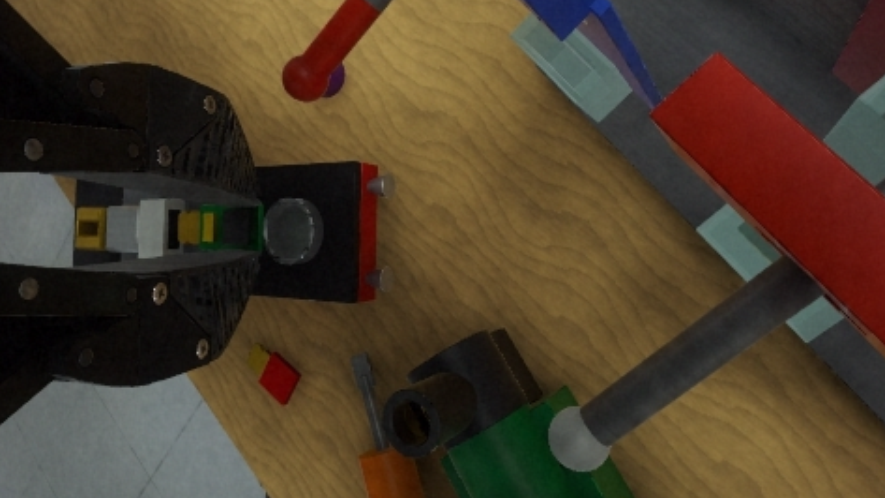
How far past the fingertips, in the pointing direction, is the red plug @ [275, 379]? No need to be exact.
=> Close to 0.05 m.
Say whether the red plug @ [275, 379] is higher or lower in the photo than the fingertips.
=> In the photo, the red plug @ [275, 379] appears lower than the fingertips.
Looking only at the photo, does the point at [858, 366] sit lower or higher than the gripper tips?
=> The point at [858, 366] is lower in the photo.
